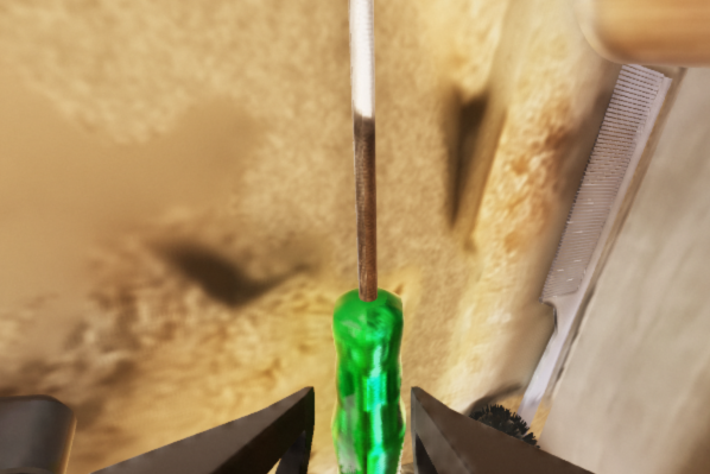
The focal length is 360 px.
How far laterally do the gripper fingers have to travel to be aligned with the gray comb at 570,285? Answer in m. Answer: Approximately 0.109m to the right.
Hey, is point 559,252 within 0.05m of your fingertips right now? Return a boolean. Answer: false
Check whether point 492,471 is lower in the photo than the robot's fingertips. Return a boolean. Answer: True.
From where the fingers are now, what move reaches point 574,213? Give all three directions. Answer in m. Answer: 0.099m to the right, 0.060m up and 0.056m forward in the hand's frame.
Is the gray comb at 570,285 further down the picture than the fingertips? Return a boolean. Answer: False.
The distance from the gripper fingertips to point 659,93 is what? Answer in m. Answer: 0.185m from the fingertips.
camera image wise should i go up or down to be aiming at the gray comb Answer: Move the hand up.
